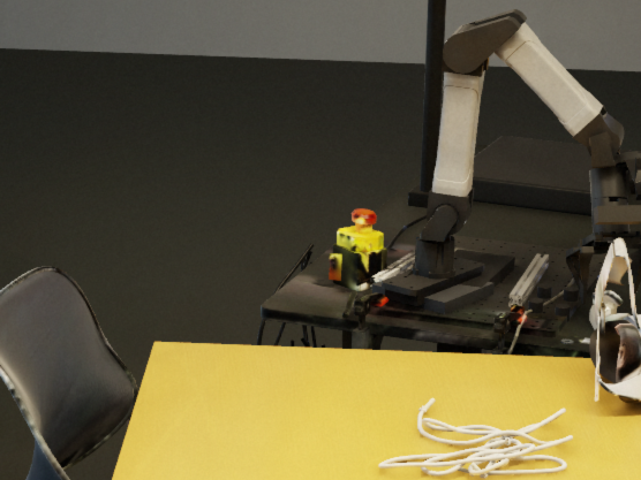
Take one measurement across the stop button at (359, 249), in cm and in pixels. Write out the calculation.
True span ≈ 8.7 cm
Endpoints: (335, 242), (387, 257)
Span in the image = √((387 − 335)² + (257 − 242)²) = 54 px
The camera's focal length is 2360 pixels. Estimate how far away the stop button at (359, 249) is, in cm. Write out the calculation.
Depth = focal length × true span ÷ span in the image = 2360 × 8.7 ÷ 54 = 380.2 cm
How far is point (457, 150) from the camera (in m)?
3.680
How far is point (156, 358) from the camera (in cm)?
348.7
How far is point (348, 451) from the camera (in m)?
3.154
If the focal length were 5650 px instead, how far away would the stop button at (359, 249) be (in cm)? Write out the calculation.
Depth = focal length × true span ÷ span in the image = 5650 × 8.7 ÷ 54 = 910.3 cm
